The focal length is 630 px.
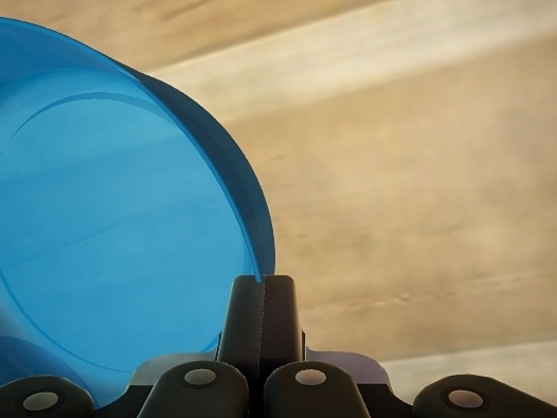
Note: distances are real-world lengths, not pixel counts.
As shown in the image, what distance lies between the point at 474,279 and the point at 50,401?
18.5 cm

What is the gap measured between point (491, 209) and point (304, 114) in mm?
75

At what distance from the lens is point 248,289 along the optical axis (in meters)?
0.114

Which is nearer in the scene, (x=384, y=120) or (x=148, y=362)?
(x=148, y=362)

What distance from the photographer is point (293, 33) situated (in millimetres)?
226

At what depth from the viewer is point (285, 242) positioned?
9.69 inches

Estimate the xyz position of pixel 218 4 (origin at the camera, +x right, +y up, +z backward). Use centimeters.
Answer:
(-2.2, 7.5, -23.0)

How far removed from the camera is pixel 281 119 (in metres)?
0.235

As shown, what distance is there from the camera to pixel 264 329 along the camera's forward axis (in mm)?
99

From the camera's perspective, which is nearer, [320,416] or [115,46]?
[320,416]

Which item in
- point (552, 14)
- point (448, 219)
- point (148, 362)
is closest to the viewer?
point (148, 362)

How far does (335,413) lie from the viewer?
0.073 meters

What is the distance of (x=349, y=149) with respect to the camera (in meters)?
0.231

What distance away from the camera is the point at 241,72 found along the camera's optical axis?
0.234 meters

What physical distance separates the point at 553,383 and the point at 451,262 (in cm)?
5.8

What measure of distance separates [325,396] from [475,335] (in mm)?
175

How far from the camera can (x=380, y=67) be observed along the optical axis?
221 mm

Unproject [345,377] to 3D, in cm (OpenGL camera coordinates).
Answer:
(0.9, -2.2, -8.1)

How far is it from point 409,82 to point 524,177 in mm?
52

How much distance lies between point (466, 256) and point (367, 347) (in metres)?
0.053

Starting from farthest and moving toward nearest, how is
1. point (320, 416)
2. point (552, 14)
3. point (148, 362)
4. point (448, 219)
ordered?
point (448, 219), point (552, 14), point (148, 362), point (320, 416)

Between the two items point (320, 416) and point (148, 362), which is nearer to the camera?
point (320, 416)

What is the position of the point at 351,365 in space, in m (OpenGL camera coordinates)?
(0.011, -0.023, -0.094)
